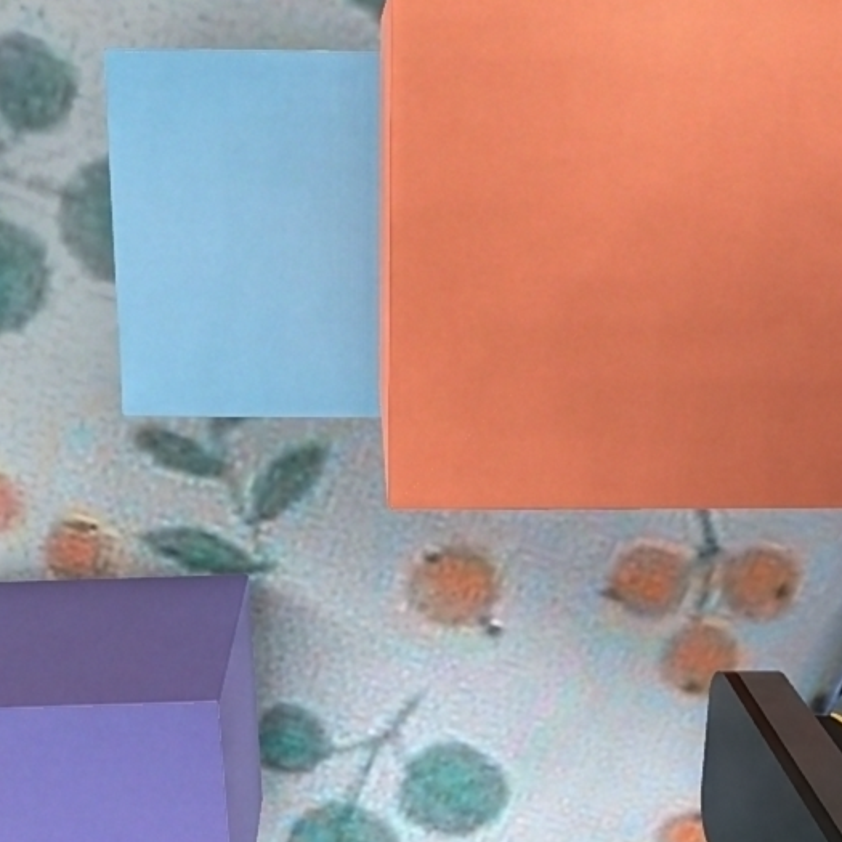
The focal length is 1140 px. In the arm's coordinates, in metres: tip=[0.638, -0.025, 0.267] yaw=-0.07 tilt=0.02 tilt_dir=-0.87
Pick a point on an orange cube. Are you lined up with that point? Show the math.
Orange cube: at (597, 162)
Going straight down, the gripper lands at: (349, 383)
Offset right in the image ≈ 0.034 m
Offset up in the image ≈ 0.064 m
Image right, in the arm's axes = (cos(yaw), sin(yaw)) = (cos(-0.07), sin(-0.07)) = (0.998, -0.070)
Image up, in the arm's axes = (-sin(yaw), cos(yaw)) = (0.070, 0.998)
Move = offset right * image right + offset up * image up = 0.034 * (0.998, -0.070) + 0.064 * (0.070, 0.998) = (0.038, 0.061) m
Goal = tip + move = (0.638, -0.025) + (0.038, 0.061) = (0.676, 0.036) m
Length of the move = sqrt(0.038^2 + 0.061^2) = 0.072 m
Lined up (within 0.02 m)? 0.072 >= 0.02, so no
